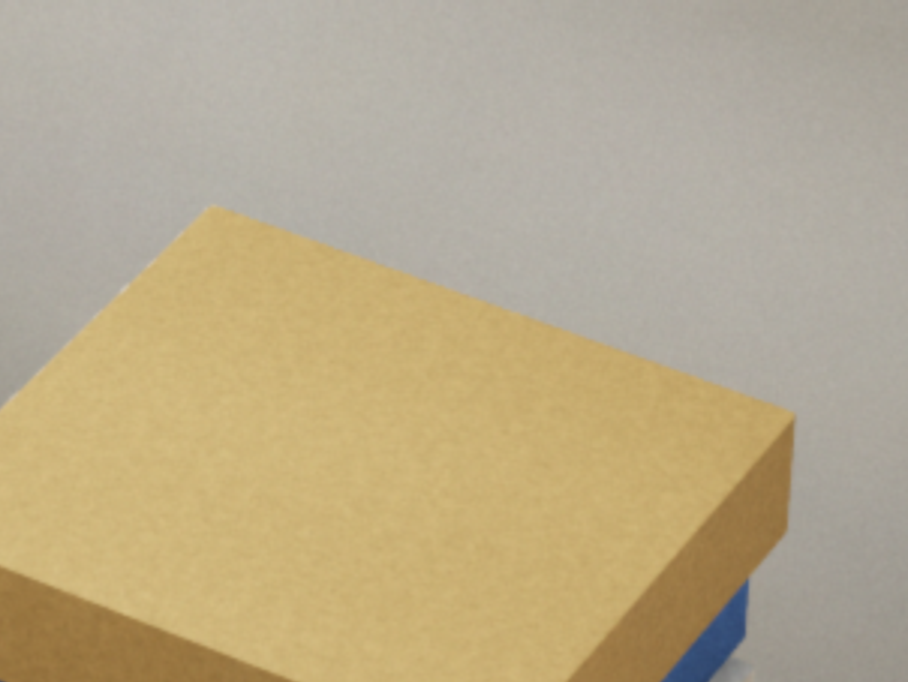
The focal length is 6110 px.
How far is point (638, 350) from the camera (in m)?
2.023
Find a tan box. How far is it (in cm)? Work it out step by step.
Location: (332, 449)
Edges: (15, 393), (678, 659)
Size in the image = √((678 − 15)² + (659 − 393)²) = 714 px
Actual size ≈ 19.9 cm
Distance from the camera = focal length × actual size ÷ size in the image = 6110 × 19.9 ÷ 714 = 170.3 cm
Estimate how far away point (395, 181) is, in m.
2.016
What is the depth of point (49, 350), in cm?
211.2
